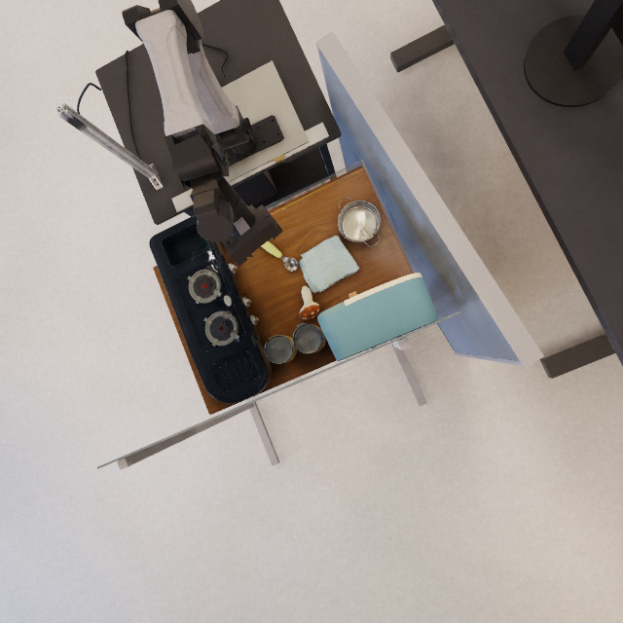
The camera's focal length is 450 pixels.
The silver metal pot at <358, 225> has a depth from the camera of 106 cm.
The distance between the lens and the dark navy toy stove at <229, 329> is 105 cm.
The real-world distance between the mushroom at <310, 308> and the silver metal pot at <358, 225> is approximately 23 cm.
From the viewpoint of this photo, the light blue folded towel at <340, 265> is 105 cm away.
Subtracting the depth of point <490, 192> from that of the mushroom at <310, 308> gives -66 cm.
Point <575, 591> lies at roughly 154 cm from the camera.
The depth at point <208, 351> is 106 cm.
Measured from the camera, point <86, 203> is 196 cm away.
